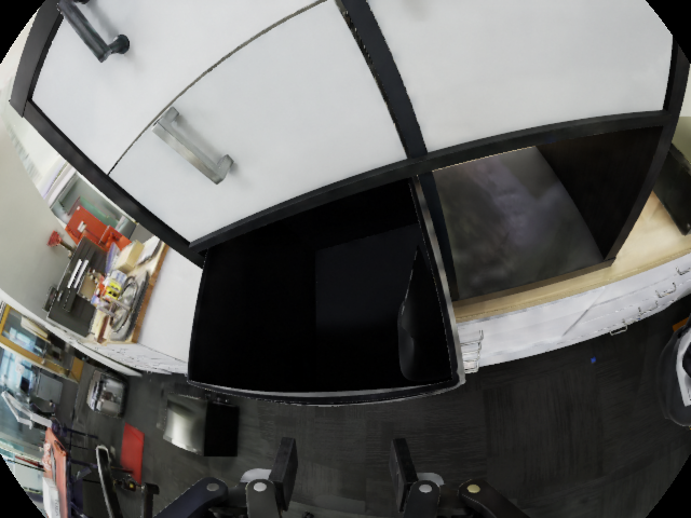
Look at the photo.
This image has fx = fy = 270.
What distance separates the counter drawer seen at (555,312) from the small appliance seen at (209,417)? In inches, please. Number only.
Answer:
71.2
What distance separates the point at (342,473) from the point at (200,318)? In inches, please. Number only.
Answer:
52.3
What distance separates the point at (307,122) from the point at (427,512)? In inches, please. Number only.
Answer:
10.6
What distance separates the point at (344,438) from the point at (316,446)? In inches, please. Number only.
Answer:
7.1
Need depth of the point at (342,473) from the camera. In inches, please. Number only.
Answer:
44.6
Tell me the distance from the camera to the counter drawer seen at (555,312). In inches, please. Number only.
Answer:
20.5
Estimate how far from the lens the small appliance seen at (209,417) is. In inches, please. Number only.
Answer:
53.4
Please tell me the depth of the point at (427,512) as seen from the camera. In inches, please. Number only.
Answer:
2.5
